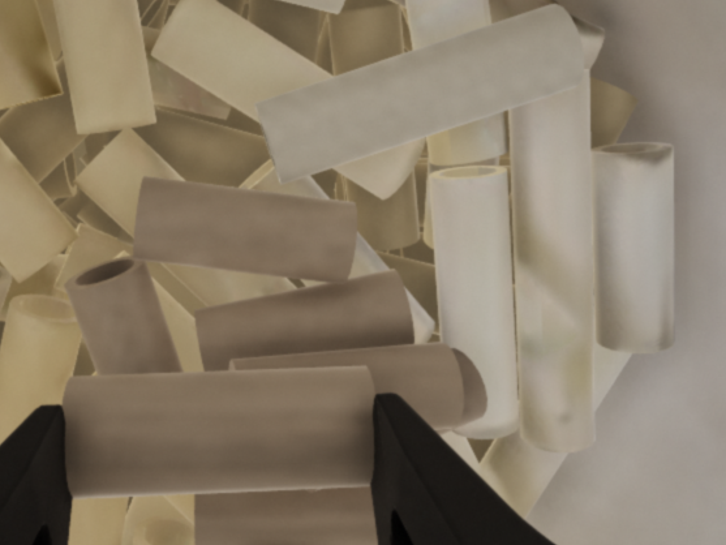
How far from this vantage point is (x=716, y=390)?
0.633ft

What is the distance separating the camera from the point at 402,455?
91mm

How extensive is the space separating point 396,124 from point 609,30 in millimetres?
71

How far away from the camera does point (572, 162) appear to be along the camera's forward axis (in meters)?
0.176

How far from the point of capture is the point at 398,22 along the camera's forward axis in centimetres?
18.1

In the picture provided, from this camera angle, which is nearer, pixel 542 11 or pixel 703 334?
pixel 542 11

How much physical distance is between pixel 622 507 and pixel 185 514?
0.355ft

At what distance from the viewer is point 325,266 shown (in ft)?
0.510

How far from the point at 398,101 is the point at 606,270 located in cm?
7.0

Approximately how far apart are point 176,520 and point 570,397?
0.100 m

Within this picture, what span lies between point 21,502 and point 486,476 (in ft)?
0.514

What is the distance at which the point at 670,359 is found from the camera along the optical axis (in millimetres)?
206

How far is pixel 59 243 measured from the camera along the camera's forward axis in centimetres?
16.2

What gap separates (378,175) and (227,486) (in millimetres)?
82

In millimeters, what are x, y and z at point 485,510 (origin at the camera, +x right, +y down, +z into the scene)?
(11, 23, 79)

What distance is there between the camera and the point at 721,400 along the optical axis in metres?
0.191

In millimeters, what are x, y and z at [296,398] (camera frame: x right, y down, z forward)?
(-9, 17, 109)

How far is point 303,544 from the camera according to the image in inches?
6.69

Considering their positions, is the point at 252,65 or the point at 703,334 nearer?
the point at 252,65

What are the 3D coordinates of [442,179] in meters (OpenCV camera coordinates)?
(0.017, -0.021, 0.175)
